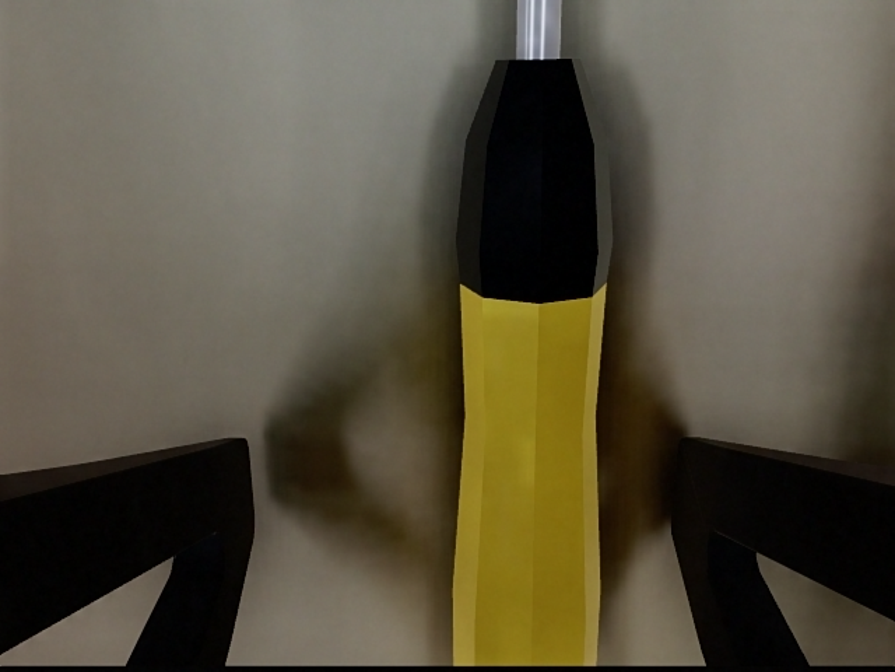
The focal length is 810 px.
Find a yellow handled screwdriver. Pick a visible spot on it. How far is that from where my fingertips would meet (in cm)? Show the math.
Where the fingertips would meet: pixel (463, 483), depth ≈ 10.9 cm
Yellow handled screwdriver: pixel (516, 480), depth ≈ 9.5 cm
Ahead = object depth - fingertip depth = 9.5 - 10.9 = -1.4 cm
Right of the fingertips ≈ 0.6 cm
Down from the fingertips ≈ -0.3 cm
Straight-line distance = √(ahead² + right² + down²) = √((-1.4)² + 0.6² + (-0.3)²) = 1.6 cm
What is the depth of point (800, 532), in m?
0.072
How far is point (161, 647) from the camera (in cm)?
8.7
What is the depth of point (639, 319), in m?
0.105
